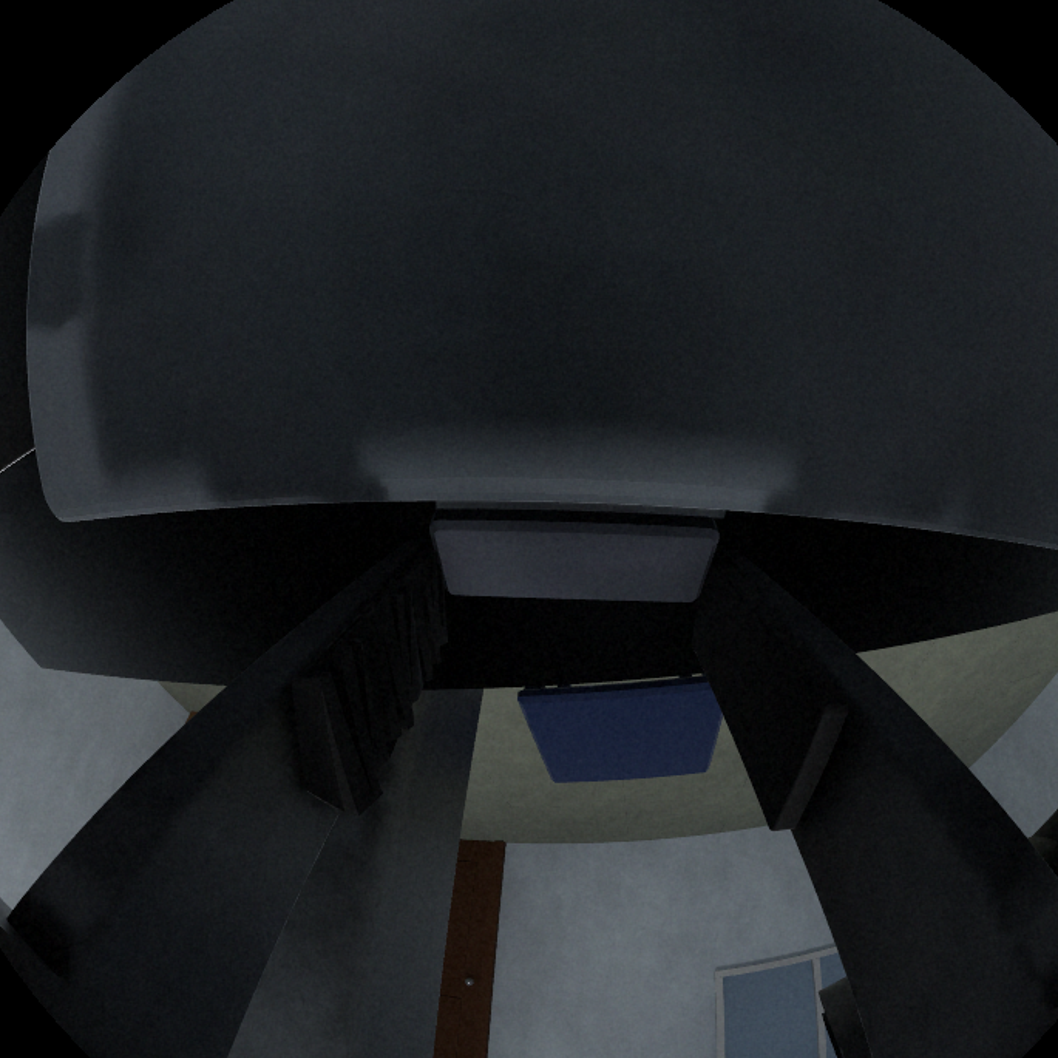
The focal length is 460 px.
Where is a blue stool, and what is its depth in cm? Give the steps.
Position in the image: (596, 740)
Opposite edges: (532, 736), (721, 722)
Span in pixels = √((721 − 532)² + (736 − 722)²) = 190 px
Actual span ≈ 32.2 cm
Distance = focal length × actual span ÷ span in pixels = 460 × 32.2 ÷ 190 = 78.0 cm
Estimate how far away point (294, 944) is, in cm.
16.4
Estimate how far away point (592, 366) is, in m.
0.05
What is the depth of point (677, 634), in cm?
17.8
